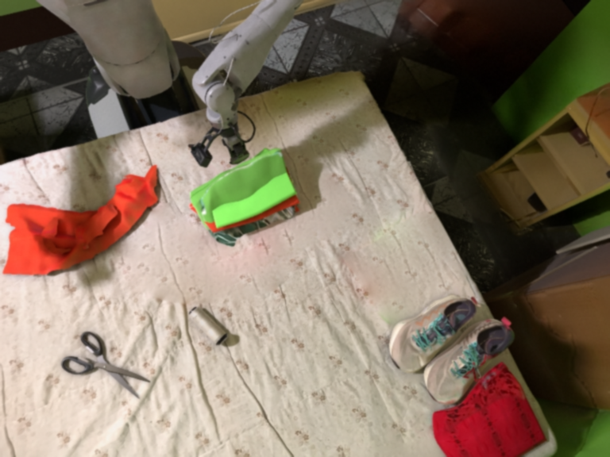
Estimate depth: the folded green fabric at 255,178. -> ~109.9 cm
How far off is the red fabric scrap at 84,232 from whoever took this picture? -> ~110.8 cm
Depth-wise, the crumpled red fabric at 36,217 or point 133,3: which comes first? -> point 133,3
The red fabric scrap at 84,232 from the crumpled red fabric at 36,217, distance? -> ~16.4 cm
How far back from the lens is point 255,220? -> ~113.0 cm
Distance of the running shoe at 411,333 from the lens? -> ~107.2 cm
